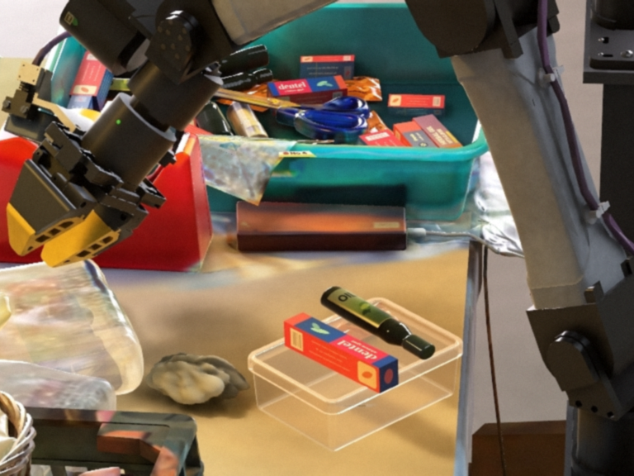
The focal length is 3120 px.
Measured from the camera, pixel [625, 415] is 7.3 feet away.
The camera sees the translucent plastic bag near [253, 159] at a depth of 8.6 feet.
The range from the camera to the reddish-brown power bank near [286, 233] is 8.6 feet.
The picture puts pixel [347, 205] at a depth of 8.7 feet.
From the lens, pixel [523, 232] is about 7.2 feet away.
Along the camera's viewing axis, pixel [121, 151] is 7.8 feet out.
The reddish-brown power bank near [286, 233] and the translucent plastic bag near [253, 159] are 0.2 feet apart.
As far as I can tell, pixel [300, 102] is 9.4 feet from the camera.
